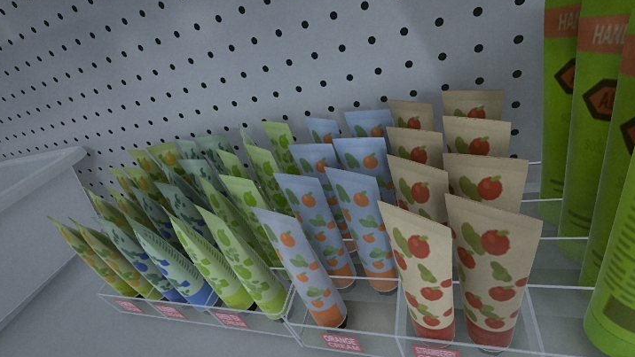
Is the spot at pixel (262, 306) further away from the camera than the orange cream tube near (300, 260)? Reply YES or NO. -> YES
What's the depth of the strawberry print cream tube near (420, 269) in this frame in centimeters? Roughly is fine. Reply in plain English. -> The camera is separated from the strawberry print cream tube near (420, 269) by 14 centimeters.
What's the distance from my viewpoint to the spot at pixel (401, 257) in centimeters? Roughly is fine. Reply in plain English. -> In this image, the depth of the spot at pixel (401, 257) is roughly 15 centimeters.
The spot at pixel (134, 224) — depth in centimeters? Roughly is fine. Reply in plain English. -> The distance from the camera to the spot at pixel (134, 224) is 22 centimeters.
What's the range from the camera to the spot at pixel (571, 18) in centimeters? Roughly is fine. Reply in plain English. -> The spot at pixel (571, 18) is at a depth of 16 centimeters.
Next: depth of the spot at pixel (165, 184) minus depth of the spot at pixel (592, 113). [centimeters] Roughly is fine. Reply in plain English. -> Seen from the camera, the spot at pixel (165, 184) lies further off than the spot at pixel (592, 113) by about 8 centimeters.
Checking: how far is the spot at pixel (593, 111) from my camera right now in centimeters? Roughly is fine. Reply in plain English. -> The distance from the camera to the spot at pixel (593, 111) is 15 centimeters.
